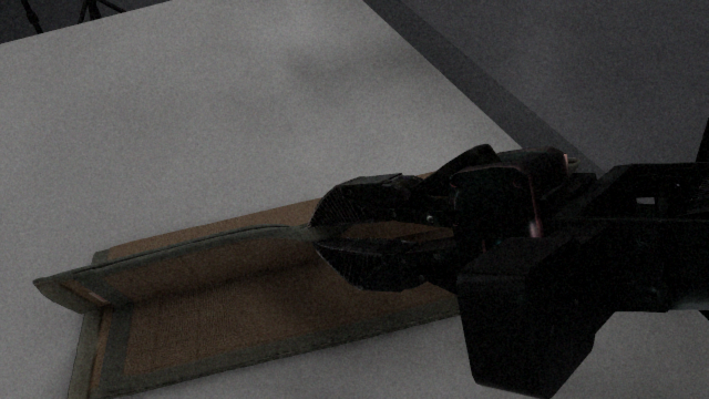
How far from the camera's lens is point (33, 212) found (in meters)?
0.643

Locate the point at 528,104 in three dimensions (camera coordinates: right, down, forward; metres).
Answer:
(0.587, -0.319, 2.053)

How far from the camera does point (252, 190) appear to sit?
0.626 metres

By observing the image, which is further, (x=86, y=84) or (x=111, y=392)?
(x=86, y=84)

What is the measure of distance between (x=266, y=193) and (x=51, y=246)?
0.215 m

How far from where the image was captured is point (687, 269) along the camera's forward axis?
238 millimetres

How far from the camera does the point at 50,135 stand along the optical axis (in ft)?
2.494

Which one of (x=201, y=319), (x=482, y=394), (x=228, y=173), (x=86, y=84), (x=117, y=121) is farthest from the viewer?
(x=86, y=84)

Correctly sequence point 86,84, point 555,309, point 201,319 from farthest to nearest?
1. point 86,84
2. point 201,319
3. point 555,309

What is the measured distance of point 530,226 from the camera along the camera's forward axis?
300mm

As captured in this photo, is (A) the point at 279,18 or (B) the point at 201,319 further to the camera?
(A) the point at 279,18

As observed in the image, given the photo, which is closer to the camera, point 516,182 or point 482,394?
point 516,182

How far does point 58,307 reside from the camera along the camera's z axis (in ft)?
1.748

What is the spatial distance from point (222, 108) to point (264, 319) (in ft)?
1.181

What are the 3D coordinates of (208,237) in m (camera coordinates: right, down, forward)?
(-0.104, 0.027, 0.437)

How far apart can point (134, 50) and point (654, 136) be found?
5.050 feet

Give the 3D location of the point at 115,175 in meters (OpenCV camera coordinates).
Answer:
(-0.265, -0.026, 0.676)

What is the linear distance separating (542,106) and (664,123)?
1.214 feet

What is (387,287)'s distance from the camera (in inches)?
15.16

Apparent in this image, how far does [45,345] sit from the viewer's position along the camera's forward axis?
0.502 m

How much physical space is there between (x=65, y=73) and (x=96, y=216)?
1.212ft

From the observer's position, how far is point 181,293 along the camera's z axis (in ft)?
1.689

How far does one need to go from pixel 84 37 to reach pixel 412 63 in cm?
55.6
